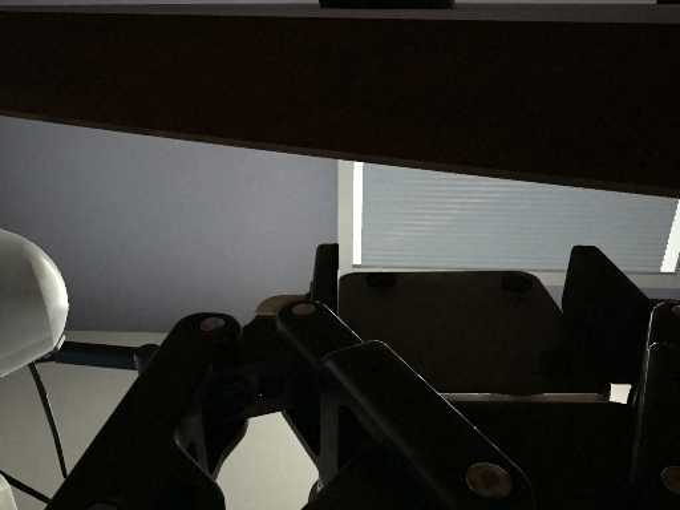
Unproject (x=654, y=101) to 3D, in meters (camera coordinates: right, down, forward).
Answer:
(0.031, -0.015, 0.056)

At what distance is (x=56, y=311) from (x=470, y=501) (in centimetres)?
40.8

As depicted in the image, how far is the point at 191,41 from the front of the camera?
7.7 centimetres

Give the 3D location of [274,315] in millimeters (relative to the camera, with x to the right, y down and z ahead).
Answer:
(-15, 14, 128)

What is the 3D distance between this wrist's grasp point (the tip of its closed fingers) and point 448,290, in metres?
0.01

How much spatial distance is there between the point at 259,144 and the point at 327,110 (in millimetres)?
11

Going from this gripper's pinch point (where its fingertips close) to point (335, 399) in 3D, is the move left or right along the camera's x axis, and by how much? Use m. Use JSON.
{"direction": "left", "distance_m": 0.034}

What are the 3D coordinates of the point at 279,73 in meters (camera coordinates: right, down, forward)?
(-0.008, -0.023, 0.071)

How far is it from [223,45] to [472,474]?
0.07 m

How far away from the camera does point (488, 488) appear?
7.1cm

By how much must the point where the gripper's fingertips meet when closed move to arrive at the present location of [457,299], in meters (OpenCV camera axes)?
(0.004, 0.011, 0.006)

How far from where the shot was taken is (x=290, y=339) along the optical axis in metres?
0.11

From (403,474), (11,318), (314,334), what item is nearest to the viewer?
(403,474)

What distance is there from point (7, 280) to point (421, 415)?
381 mm

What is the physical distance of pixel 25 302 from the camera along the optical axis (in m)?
0.39

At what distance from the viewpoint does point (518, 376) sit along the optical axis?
0.14m

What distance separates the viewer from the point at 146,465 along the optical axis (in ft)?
0.26

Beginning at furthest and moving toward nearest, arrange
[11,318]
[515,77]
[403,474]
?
[11,318]
[403,474]
[515,77]

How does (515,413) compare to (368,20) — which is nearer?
(368,20)

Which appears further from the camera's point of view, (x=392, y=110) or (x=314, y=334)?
(x=314, y=334)

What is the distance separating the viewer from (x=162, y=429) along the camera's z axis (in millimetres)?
87

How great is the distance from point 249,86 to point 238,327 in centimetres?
5.6

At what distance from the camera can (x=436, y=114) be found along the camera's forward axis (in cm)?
6.3

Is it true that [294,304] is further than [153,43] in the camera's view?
Yes

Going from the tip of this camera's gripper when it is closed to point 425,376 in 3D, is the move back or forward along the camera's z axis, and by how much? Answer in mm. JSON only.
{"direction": "back", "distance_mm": 31}

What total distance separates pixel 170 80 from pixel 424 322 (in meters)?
0.11

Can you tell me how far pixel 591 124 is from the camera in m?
0.06
